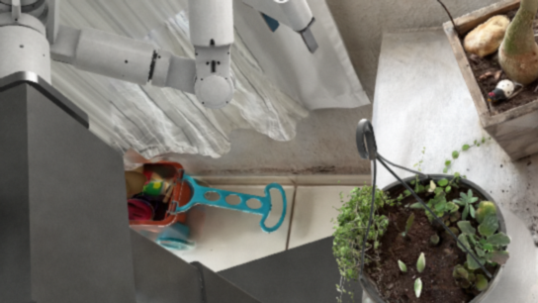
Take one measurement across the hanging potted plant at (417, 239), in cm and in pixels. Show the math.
Actual size ≈ 27.9 cm
Opposite edges: (350, 200), (495, 285)
Apparent size = √((495 − 350)² + (285 − 200)²) = 168 px
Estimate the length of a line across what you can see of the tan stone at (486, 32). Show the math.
Actual size ≈ 4.8 cm
Opposite edges: (480, 24), (497, 47)
Apparent size = √((497 − 480)² + (47 − 24)²) = 29 px
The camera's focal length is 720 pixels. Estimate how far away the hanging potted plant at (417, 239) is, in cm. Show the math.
Depth = focal length × actual size / apparent size = 720 × 27.9 / 168 = 119.6 cm
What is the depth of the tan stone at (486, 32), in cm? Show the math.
Depth = focal length × actual size / apparent size = 720 × 4.8 / 29 = 119.2 cm
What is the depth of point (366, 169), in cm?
218.1
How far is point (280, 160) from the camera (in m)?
2.198
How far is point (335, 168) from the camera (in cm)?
220.3
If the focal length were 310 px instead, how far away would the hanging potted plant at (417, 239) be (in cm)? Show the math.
Depth = focal length × actual size / apparent size = 310 × 27.9 / 168 = 51.5 cm
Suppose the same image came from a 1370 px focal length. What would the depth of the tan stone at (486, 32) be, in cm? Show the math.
Depth = focal length × actual size / apparent size = 1370 × 4.8 / 29 = 226.8 cm
